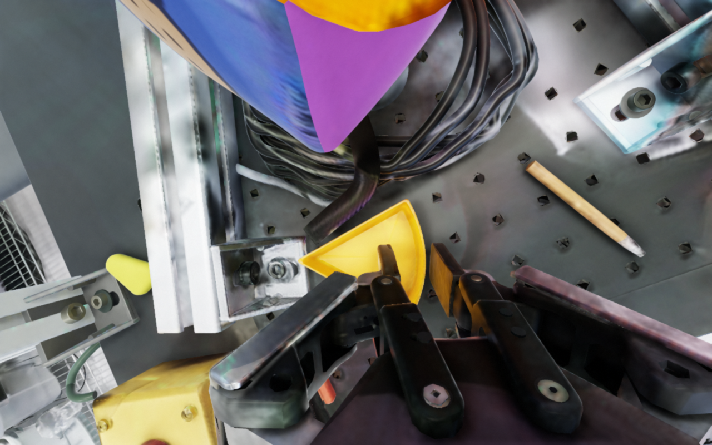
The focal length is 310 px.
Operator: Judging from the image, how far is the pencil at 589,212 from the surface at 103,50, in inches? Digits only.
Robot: 13.0
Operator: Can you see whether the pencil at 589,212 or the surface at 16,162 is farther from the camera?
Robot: surface at 16,162
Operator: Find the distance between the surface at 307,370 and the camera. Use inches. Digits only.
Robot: 4.1
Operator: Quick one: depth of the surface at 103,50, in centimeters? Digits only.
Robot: 22.6
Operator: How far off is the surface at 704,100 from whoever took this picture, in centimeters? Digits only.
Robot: 14.5
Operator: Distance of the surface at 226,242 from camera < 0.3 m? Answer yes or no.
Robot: Yes.
